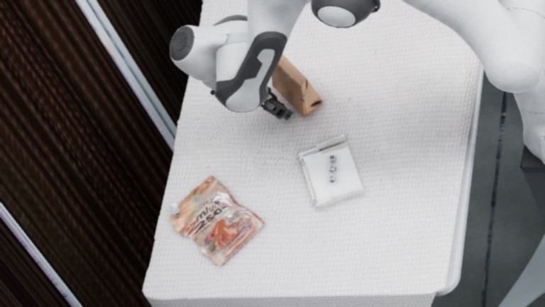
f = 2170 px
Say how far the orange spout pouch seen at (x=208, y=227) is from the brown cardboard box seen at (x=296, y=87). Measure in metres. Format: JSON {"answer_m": 0.33}
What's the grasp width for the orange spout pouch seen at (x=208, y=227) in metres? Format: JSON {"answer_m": 0.12}
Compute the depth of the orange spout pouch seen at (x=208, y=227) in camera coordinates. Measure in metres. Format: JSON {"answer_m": 4.25}
